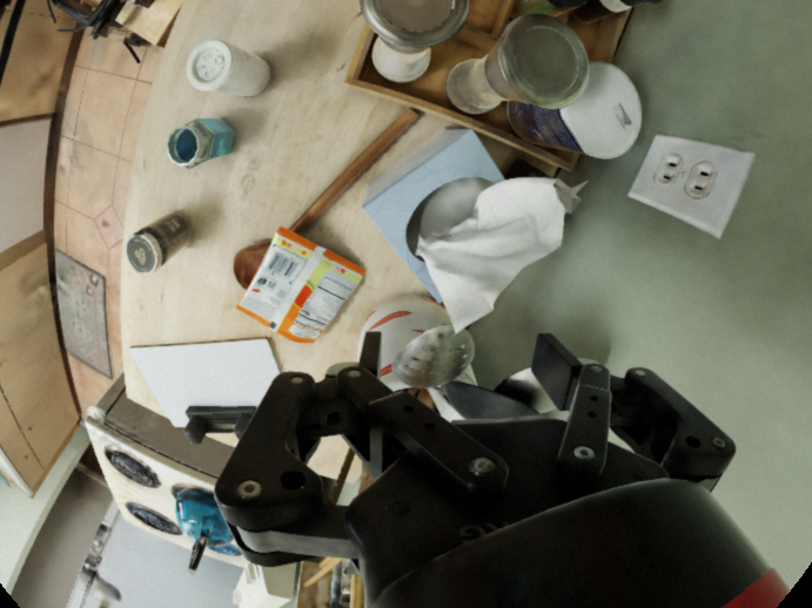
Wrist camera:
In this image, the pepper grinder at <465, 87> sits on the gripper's right.
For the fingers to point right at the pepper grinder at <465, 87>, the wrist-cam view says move up.
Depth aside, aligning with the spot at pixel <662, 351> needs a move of 15.3 centimeters to the right and 2.3 centimeters down.
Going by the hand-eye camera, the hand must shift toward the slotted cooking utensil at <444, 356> down.
